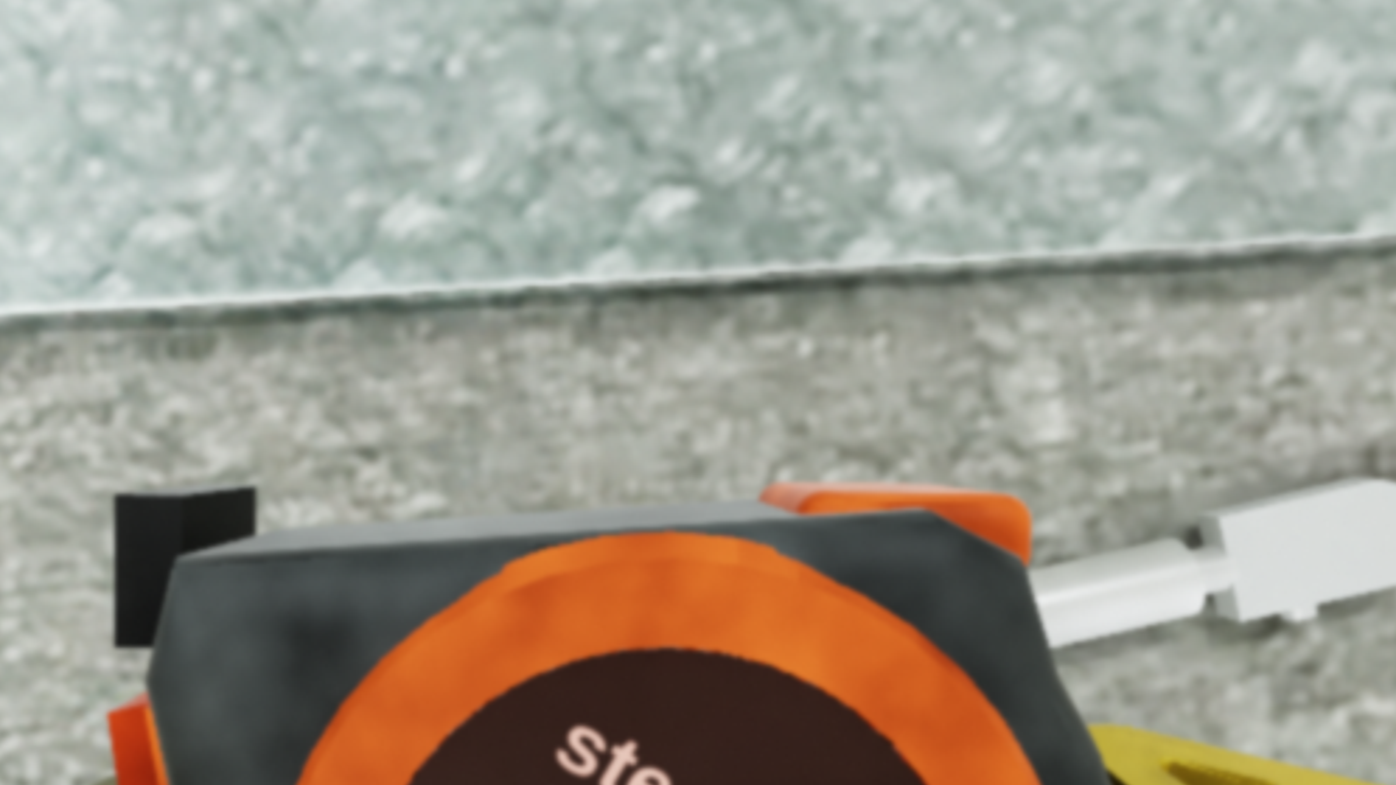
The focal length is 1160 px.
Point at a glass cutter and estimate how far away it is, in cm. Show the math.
Location: (1282, 553)
Endpoints: (1224, 507), (1251, 619)
Size in the image = sqrt((1251 - 1224)**2 + (619 - 507)**2) = 115 px
Real size ~ 1.5 cm
Distance from the camera = focal length * real size / size in the image = 1160 * 1.5 / 115 = 15.1 cm
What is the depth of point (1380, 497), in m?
0.150
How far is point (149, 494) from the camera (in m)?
0.082
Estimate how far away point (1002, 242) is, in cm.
15.2
